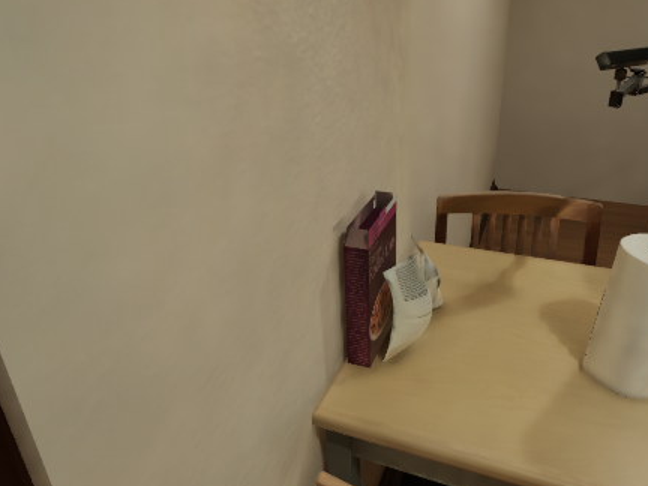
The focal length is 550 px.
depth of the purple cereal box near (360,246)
about 39.8 in
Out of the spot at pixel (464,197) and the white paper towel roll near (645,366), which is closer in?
the white paper towel roll near (645,366)
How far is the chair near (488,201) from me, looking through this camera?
about 65.4 in
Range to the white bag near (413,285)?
about 44.1 in
